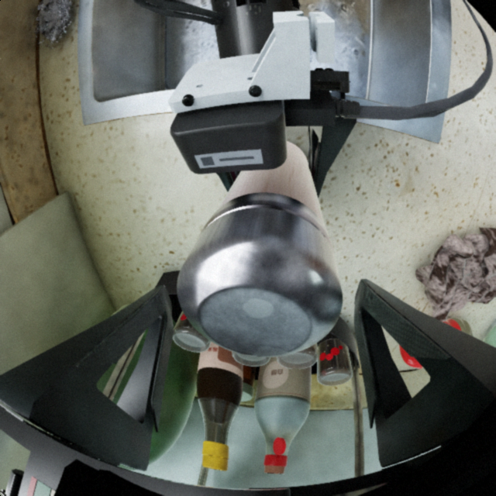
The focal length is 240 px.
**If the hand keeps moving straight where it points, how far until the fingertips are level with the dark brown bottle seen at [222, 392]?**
43 mm.

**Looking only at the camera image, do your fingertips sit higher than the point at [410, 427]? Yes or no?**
Yes.

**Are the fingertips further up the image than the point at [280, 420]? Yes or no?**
Yes.

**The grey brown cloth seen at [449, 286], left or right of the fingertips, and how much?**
Right by 282 mm.

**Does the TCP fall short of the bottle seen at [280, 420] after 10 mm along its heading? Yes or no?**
Yes.

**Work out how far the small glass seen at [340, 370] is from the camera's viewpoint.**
308 mm.

